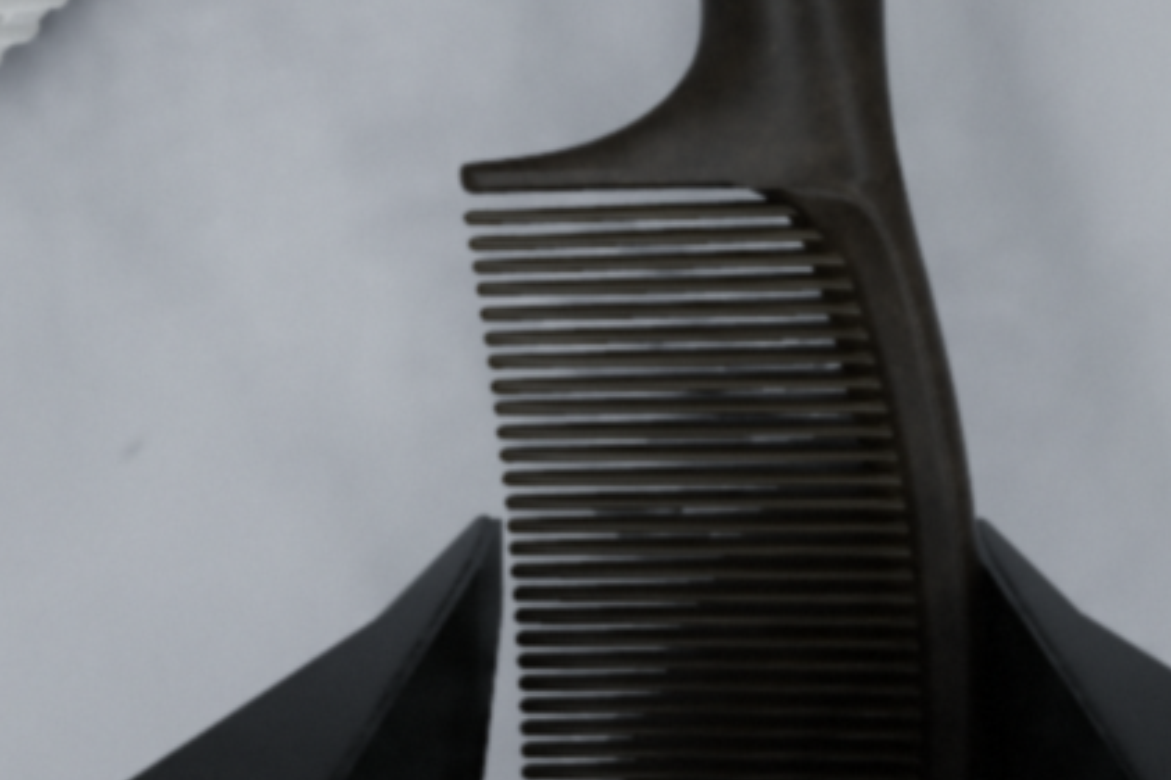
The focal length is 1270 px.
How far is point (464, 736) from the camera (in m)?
0.129
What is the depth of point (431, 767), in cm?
11.7
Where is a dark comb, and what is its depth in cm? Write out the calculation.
Position in the image: (806, 684)
Opposite edges: (519, 249), (912, 211)
Apparent span = √((912 − 519)² + (249 − 211)²) = 395 px
True span ≈ 4.1 cm
Distance = focal length × true span / apparent span = 1270 × 4.1 / 395 = 13.2 cm
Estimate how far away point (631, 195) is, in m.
0.192
